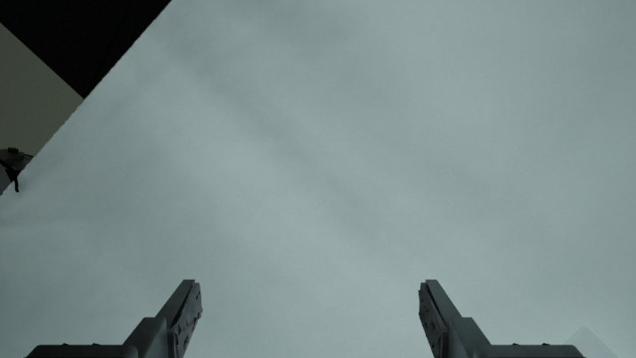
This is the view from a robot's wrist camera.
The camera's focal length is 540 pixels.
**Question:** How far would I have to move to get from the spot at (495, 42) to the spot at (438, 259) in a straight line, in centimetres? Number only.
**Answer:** 19.2

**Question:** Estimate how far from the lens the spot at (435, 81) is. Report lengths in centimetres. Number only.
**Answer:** 45.7

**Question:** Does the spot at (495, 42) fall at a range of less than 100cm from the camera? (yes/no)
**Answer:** Yes

